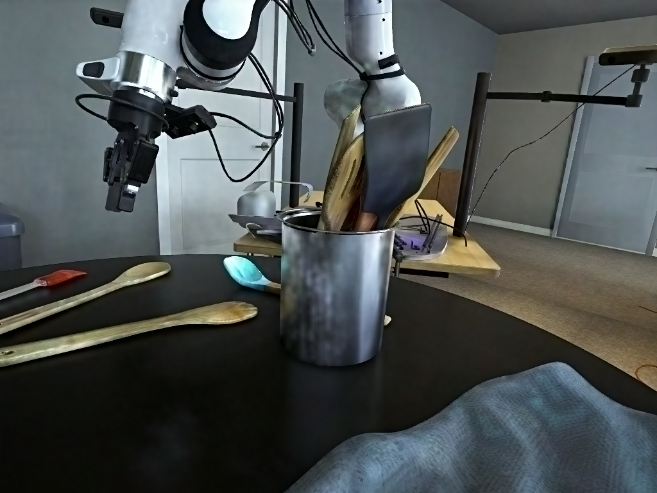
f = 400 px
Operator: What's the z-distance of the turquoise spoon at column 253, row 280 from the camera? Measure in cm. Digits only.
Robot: 69.1
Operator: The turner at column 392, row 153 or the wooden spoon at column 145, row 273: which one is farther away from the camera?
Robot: wooden spoon
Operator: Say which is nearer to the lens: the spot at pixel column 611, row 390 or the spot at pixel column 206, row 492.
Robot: spot at pixel column 206, row 492
